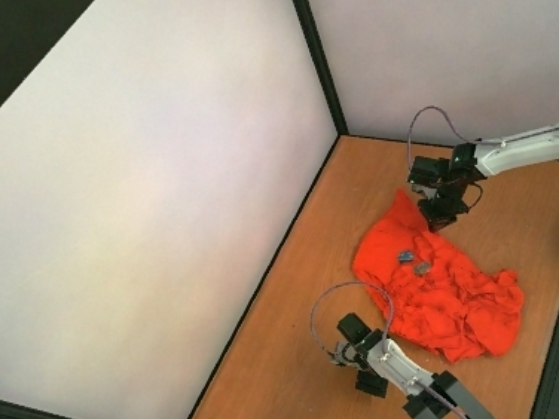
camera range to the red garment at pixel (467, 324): 1.10m
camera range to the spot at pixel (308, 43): 1.31m
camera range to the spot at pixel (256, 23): 1.09m
